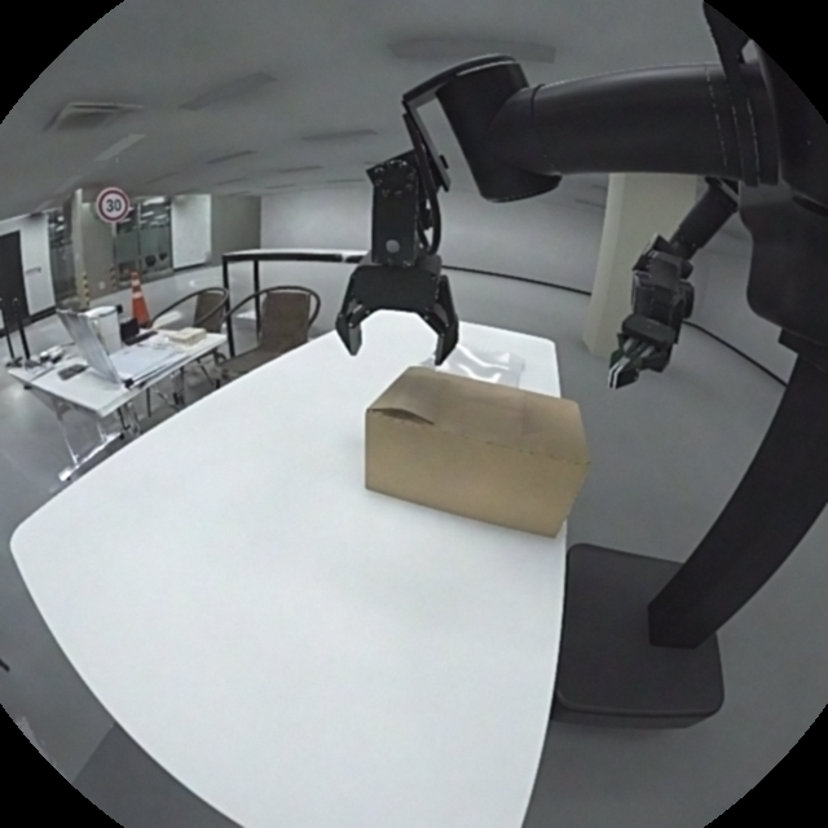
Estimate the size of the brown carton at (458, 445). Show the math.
True size ~ 21.8 cm
Edges: (364, 424), (585, 475)
Apparent size = sqrt((585 - 364)**2 + (475 - 424)**2) = 227 px
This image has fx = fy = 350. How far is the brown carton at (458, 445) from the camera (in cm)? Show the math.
Distance from the camera = focal length * true size / apparent size = 350 * 21.8 / 227 = 33.6 cm
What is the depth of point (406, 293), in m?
0.315
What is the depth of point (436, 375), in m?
0.425
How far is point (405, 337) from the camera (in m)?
0.905
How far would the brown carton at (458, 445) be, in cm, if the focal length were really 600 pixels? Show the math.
Distance from the camera = focal length * true size / apparent size = 600 * 21.8 / 227 = 57.6 cm
